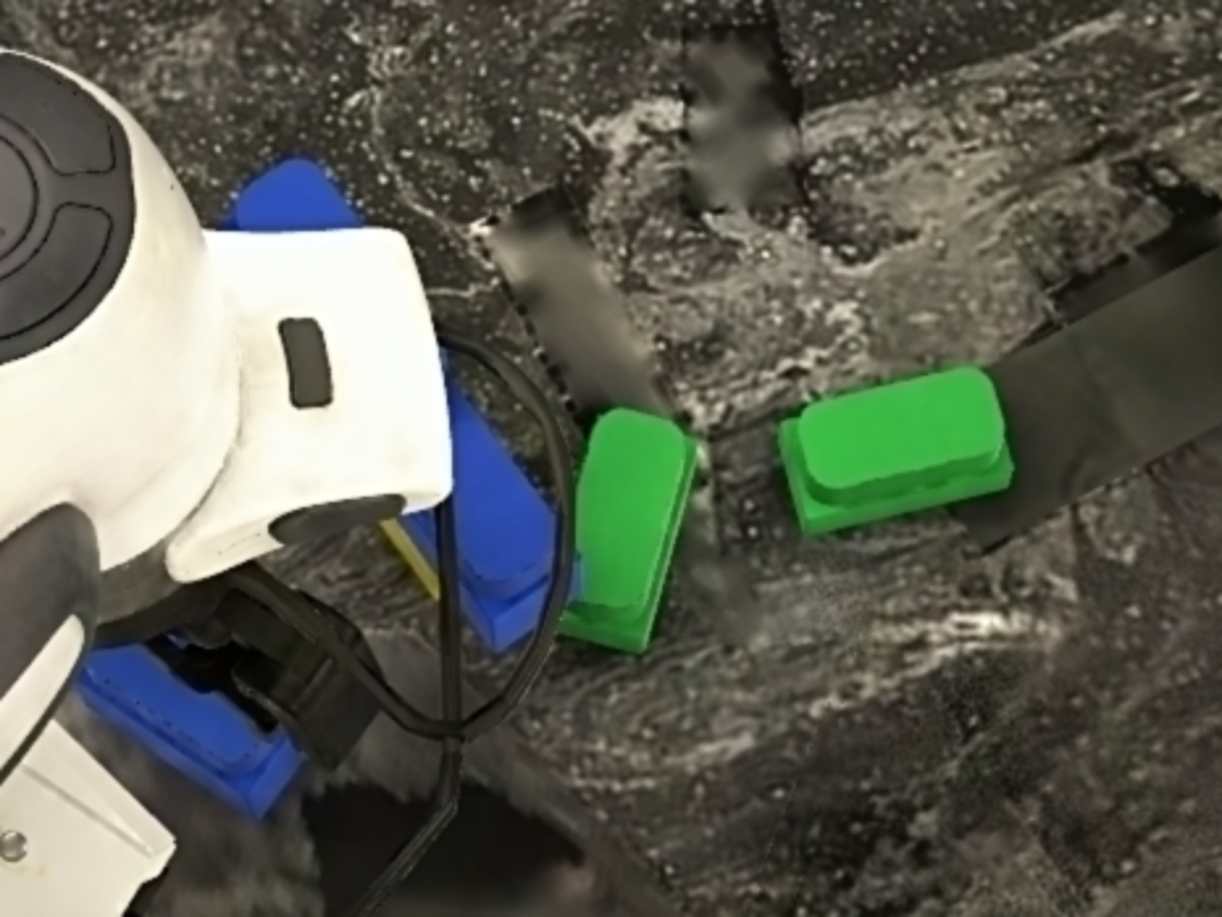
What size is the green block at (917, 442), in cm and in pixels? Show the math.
Physical size: about 6.6 cm
Endpoints: (786, 475), (1003, 422)
Apparent size = sqrt((1003 - 786)^2 + (475 - 422)^2) = 223 px
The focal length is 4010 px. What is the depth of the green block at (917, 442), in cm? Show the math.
Depth = focal length * physical size / apparent size = 4010 * 6.6 / 223 = 118.7 cm
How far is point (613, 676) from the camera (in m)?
1.168
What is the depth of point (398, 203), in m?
1.215
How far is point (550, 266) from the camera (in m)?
1.208
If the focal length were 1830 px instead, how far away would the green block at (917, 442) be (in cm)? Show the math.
Depth = focal length * physical size / apparent size = 1830 * 6.6 / 223 = 54.2 cm
